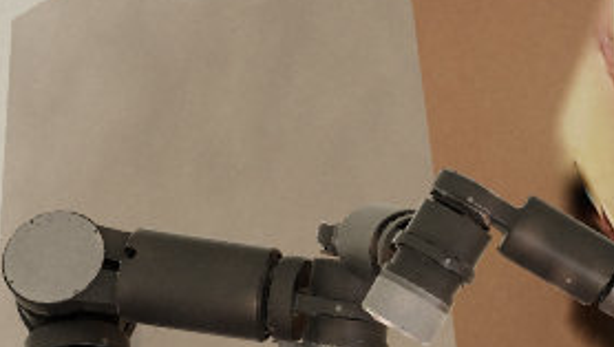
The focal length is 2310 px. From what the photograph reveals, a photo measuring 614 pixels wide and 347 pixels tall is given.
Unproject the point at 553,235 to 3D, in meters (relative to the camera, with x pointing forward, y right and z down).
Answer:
(1.699, 0.181, 0.045)

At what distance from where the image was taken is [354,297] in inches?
75.25

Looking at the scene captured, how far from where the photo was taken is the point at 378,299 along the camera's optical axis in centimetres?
169.8

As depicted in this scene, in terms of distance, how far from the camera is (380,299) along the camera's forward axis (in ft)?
5.568

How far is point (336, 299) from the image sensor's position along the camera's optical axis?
6.269 feet

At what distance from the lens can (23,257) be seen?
2013mm

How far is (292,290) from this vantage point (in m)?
1.925

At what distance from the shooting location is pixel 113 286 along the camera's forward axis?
1.983 meters

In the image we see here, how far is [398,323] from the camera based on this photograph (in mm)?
1688

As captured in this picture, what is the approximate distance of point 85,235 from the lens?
6.608 feet
